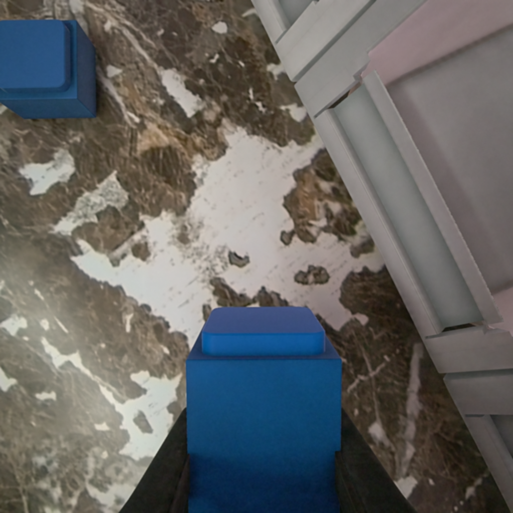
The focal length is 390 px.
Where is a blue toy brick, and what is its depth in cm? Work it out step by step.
Location: (46, 83)
Edges: (48, 19), (48, 118)
Apparent size = 118 - 19 = 99 px
True size ~ 3.8 cm
Depth = focal length * true size / apparent size = 390 * 3.8 / 99 = 15.0 cm
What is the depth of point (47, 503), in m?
0.164
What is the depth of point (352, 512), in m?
0.068
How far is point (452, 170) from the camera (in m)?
0.171
